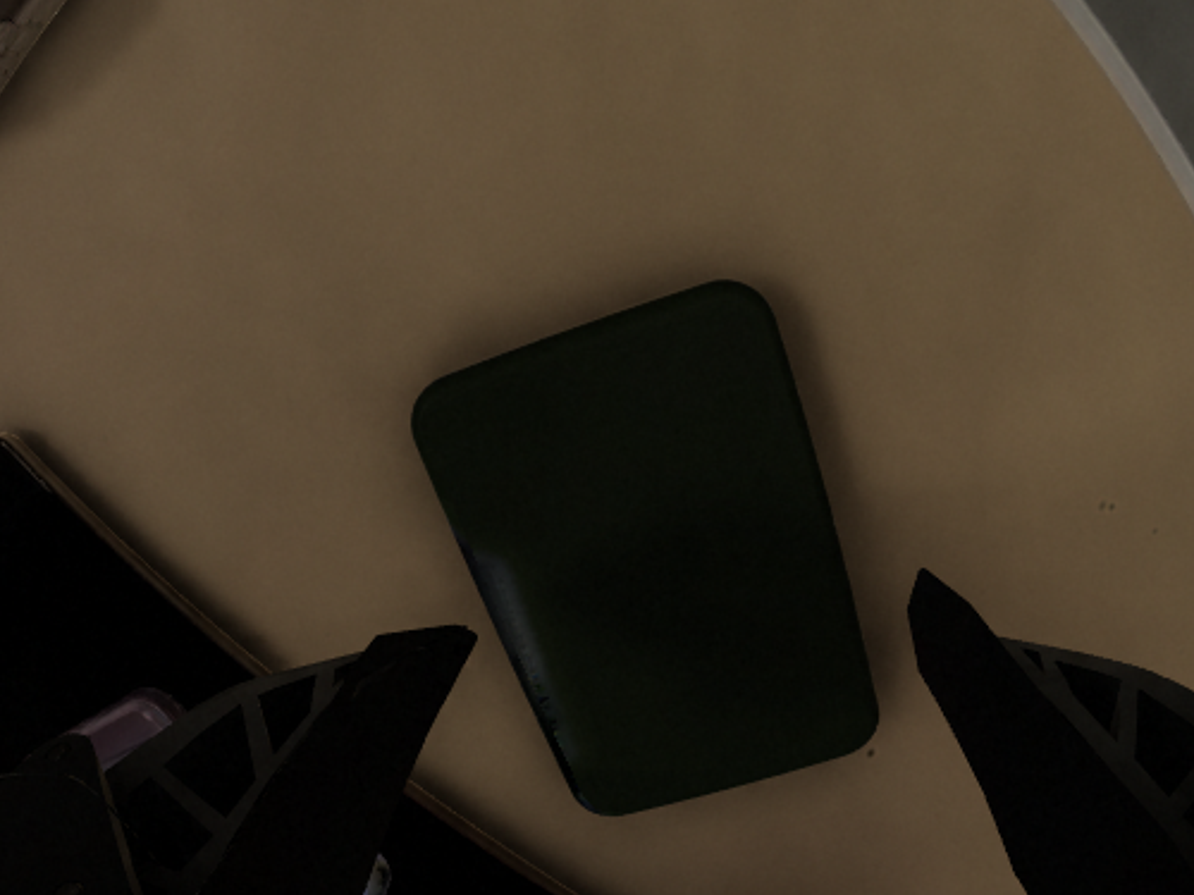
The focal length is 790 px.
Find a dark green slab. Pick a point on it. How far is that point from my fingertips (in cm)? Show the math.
Where the fingertips would meet: at (688, 619), depth: about 12.8 cm
Dark green slab: at (617, 488), depth: about 13.5 cm
Forward = object depth - fingertip depth = 13.5 - 12.8 = 0.7 cm
Right of the fingertips: about -1.1 cm
Down from the fingertips: about -2.2 cm
Distance = sqrt(forward^2 + right^2 + down^2) = sqrt(0.7^2 + (-1.1)^2 + (-2.2)^2) = 2.6 cm
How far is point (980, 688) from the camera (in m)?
0.099
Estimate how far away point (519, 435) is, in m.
0.133
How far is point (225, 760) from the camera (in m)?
0.085
